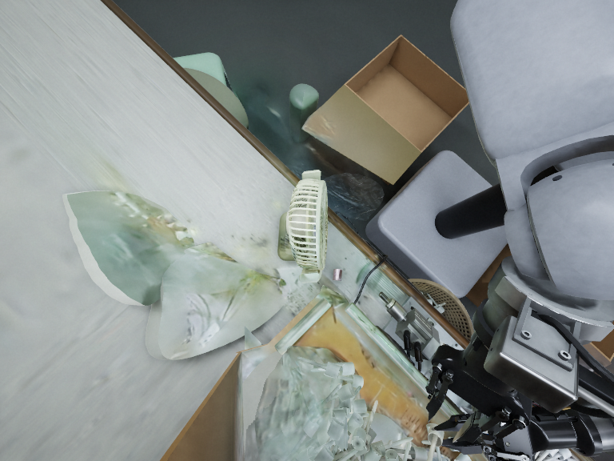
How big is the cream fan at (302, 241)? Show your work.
Actual size ~ 20.7 cm
Edges: (300, 281), (306, 171)
Size in the image = sqrt((306 - 300)**2 + (281 - 171)**2) = 110 px
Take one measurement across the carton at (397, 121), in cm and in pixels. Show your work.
Actual size ~ 46.8 cm
Edges: (351, 78), (425, 147)
Size in the image = sqrt((425 - 351)**2 + (147 - 78)**2) = 101 px
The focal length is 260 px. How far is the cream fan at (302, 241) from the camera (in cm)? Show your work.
Distance = focal length * actual size / size in the image = 260 * 20.7 / 110 = 48.9 cm
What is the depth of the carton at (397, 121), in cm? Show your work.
Distance = focal length * actual size / size in the image = 260 * 46.8 / 101 = 120.5 cm
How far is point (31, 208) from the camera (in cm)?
59.8
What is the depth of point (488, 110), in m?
0.21
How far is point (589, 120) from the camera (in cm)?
17.3
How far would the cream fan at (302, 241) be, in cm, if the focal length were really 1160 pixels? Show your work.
Distance = focal length * actual size / size in the image = 1160 * 20.7 / 110 = 218.3 cm
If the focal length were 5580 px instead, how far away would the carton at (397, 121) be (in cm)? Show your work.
Distance = focal length * actual size / size in the image = 5580 * 46.8 / 101 = 2585.6 cm
